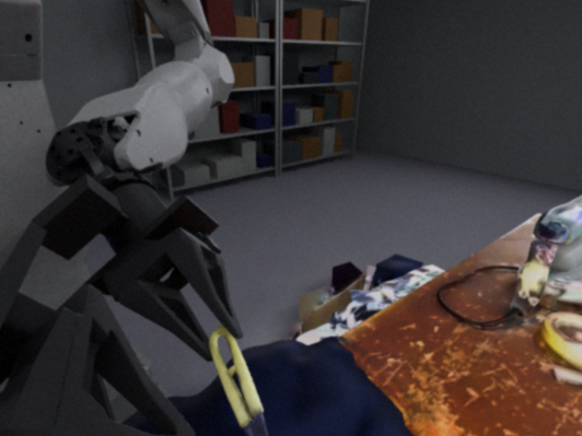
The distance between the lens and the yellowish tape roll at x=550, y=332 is 18.6 in.
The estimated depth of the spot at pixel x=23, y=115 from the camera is 16.1 in.
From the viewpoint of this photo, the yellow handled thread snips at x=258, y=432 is 6.9 in away.
